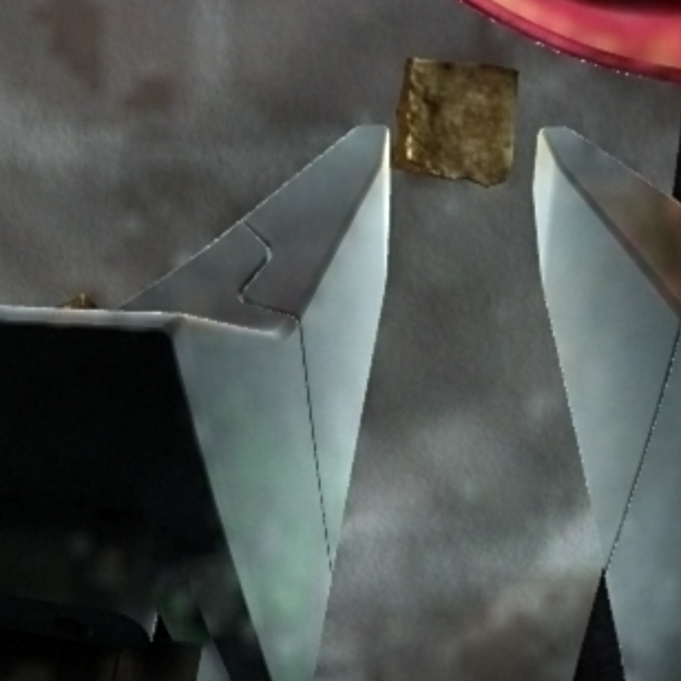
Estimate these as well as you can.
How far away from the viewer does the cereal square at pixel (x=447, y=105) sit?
Roughly 0.13 metres.

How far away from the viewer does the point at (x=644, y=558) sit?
Roughly 0.07 metres.

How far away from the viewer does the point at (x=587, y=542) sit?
Roughly 0.16 metres.

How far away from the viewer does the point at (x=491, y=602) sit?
Roughly 0.17 metres.

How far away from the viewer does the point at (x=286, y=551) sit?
Roughly 0.07 metres.

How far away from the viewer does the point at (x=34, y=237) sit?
Roughly 0.15 metres.

